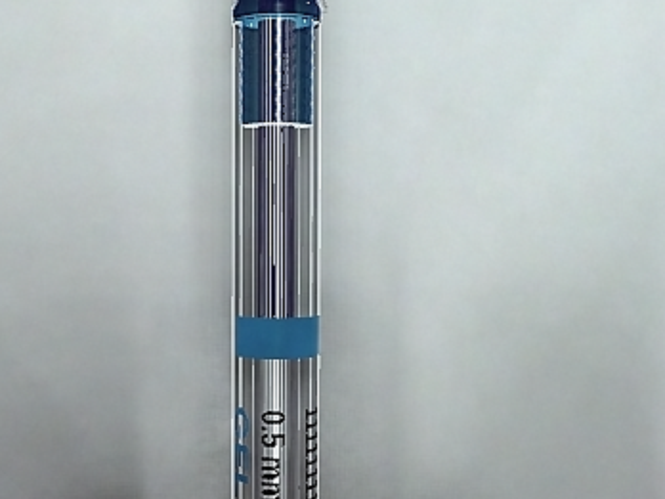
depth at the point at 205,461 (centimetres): 12
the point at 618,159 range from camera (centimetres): 13
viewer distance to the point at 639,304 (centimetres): 13
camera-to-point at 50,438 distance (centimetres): 12
